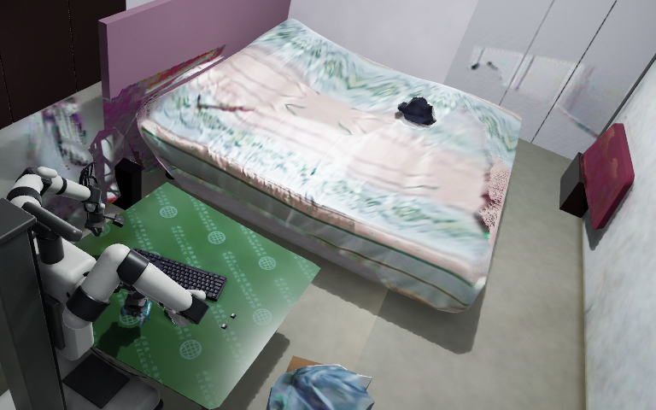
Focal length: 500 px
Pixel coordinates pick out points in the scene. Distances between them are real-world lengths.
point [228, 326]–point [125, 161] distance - 4 feet.
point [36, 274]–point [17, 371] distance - 1 foot.
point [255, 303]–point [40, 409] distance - 3 feet.
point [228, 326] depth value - 7 feet.
